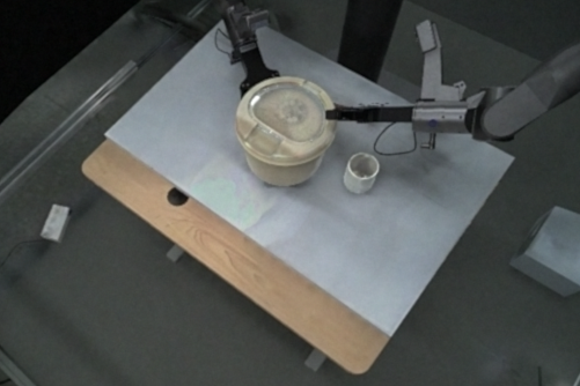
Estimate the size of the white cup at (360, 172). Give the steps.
Physical size ≈ 8.6 cm
Endpoints: (354, 192), (367, 153)
Size in pixels = √((367 − 354)² + (192 − 153)²) = 41 px
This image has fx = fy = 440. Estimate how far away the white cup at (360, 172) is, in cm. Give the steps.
Distance = focal length × physical size / size in pixels = 440 × 8.6 / 41 = 92.3 cm
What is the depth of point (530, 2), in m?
2.014
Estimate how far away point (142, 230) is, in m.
1.693
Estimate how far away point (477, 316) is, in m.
1.489
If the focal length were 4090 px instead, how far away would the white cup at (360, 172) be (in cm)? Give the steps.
Distance = focal length × physical size / size in pixels = 4090 × 8.6 / 41 = 857.9 cm
